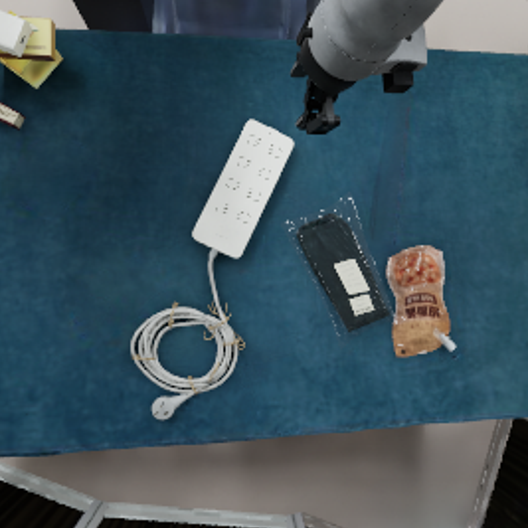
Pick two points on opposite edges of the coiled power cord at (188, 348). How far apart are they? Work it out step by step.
Real span ≈ 16.0 cm
Opposite edges: (146, 376), (227, 324)
Span in pixels = √((227 - 146)² + (376 - 324)²) = 96 px
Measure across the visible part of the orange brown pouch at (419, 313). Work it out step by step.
Real span ≈ 20.0 cm
Opposite edges: (413, 247), (423, 353)
Span in pixels = √((423 - 413)² + (353 - 247)²) = 106 px
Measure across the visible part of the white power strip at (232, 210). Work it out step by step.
Real span ≈ 25.3 cm
Opposite edges: (209, 258), (273, 128)
Span in pixels = √((273 - 209)² + (258 - 128)²) = 145 px
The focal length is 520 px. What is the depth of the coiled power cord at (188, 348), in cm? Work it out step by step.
Depth = focal length × real span / span in pixels = 520 × 16.0 / 96 = 86.7 cm
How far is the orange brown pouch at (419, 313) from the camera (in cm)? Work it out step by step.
Depth = focal length × real span / span in pixels = 520 × 20.0 / 106 = 98.1 cm
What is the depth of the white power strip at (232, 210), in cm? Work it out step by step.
Depth = focal length × real span / span in pixels = 520 × 25.3 / 145 = 90.7 cm
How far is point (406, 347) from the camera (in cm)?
95.6
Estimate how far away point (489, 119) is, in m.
1.010
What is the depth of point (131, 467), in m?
1.505
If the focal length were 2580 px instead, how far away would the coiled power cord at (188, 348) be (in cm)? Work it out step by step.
Depth = focal length × real span / span in pixels = 2580 × 16.0 / 96 = 430.0 cm
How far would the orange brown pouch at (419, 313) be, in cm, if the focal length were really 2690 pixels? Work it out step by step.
Depth = focal length × real span / span in pixels = 2690 × 20.0 / 106 = 507.5 cm
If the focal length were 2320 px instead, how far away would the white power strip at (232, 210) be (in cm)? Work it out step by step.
Depth = focal length × real span / span in pixels = 2320 × 25.3 / 145 = 404.8 cm
